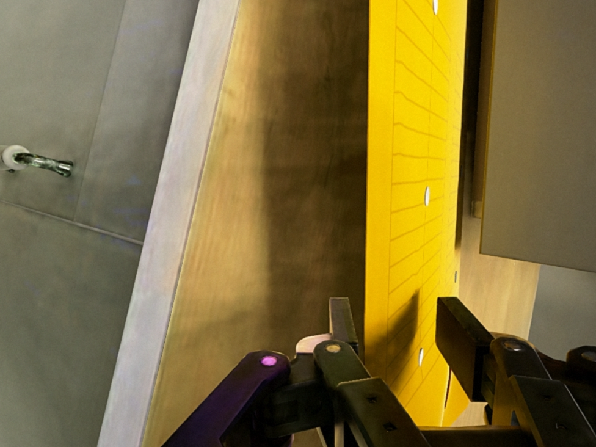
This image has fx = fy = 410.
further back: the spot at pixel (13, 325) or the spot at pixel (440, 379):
The spot at pixel (13, 325)
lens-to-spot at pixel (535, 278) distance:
61.8 cm
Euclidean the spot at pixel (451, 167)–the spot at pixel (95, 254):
21.1 cm
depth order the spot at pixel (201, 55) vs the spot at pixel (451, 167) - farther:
The spot at pixel (451, 167)
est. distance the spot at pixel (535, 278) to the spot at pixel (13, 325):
65.0 cm
